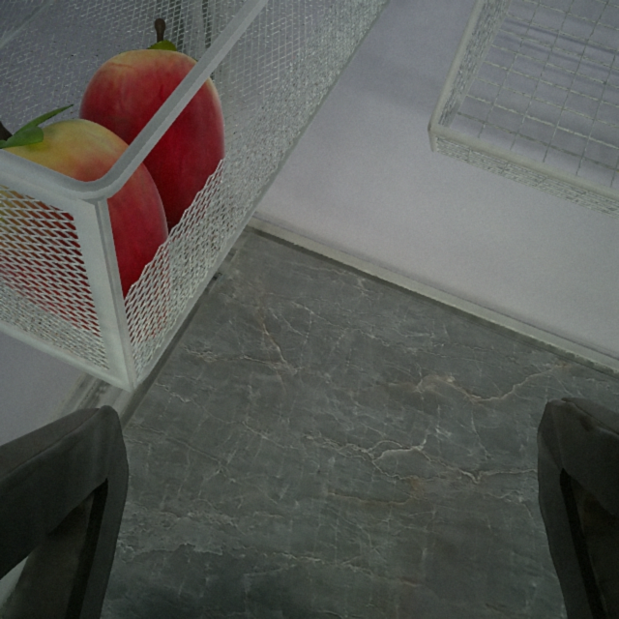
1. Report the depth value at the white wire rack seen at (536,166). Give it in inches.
10.0 inches
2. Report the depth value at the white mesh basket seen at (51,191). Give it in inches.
5.7 inches
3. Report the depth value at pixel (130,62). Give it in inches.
9.4 inches
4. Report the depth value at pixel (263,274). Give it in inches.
23.0 inches
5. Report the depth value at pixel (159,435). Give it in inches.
19.9 inches
